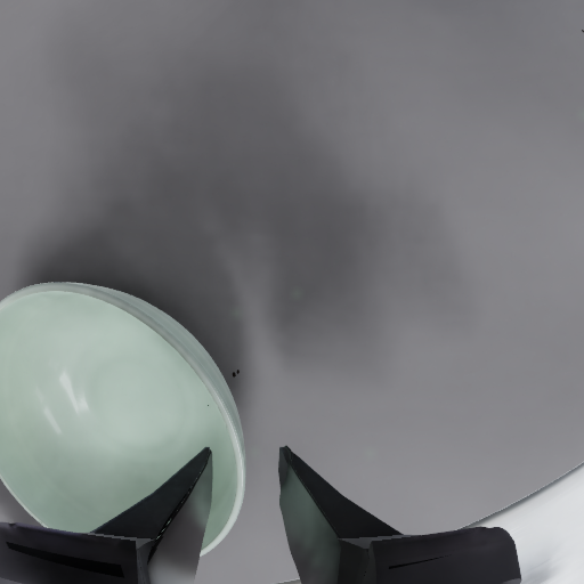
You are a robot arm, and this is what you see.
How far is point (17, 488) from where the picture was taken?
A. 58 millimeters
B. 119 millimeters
B.

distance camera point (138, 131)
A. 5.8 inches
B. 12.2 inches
A.

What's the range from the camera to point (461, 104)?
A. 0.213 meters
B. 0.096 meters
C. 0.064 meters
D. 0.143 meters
D.

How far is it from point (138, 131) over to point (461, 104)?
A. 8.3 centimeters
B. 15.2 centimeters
B.

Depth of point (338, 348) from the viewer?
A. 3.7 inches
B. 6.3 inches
B.

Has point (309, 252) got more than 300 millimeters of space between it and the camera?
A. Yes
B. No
B.

